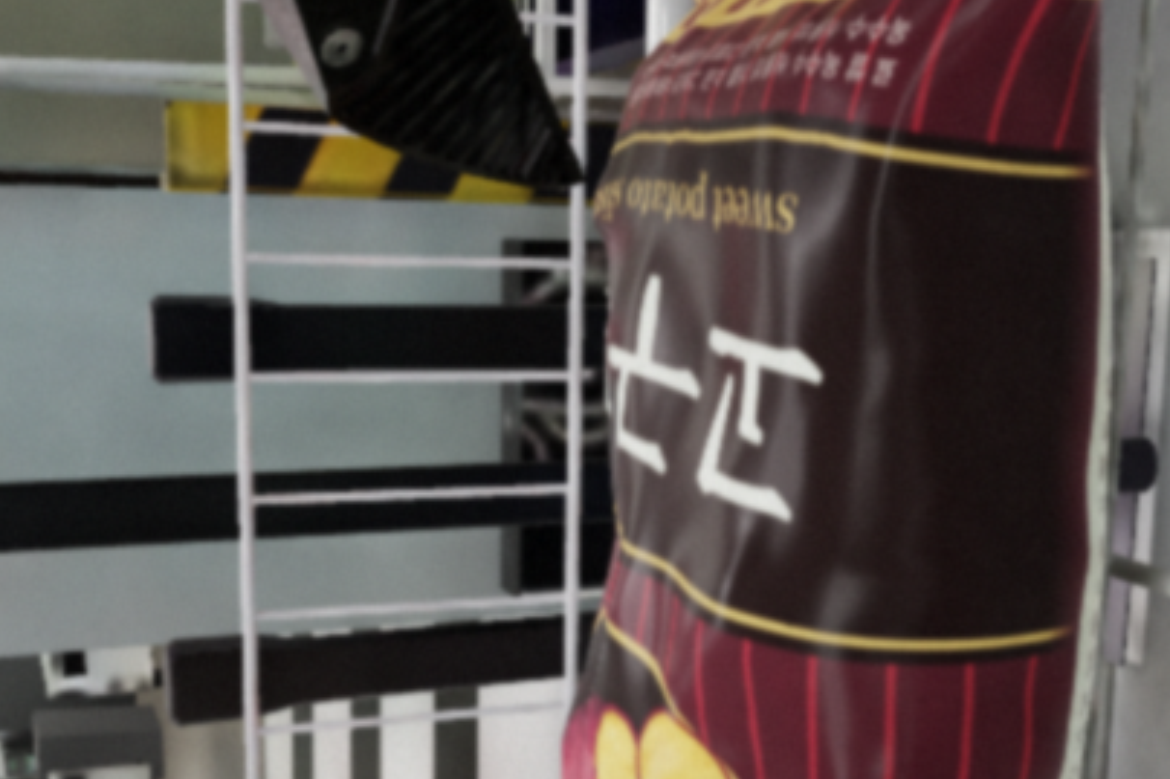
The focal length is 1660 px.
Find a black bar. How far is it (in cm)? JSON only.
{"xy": [473, 664], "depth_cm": 161.4}
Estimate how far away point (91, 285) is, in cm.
198.4
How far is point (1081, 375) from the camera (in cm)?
20.5
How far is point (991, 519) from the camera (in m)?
0.20
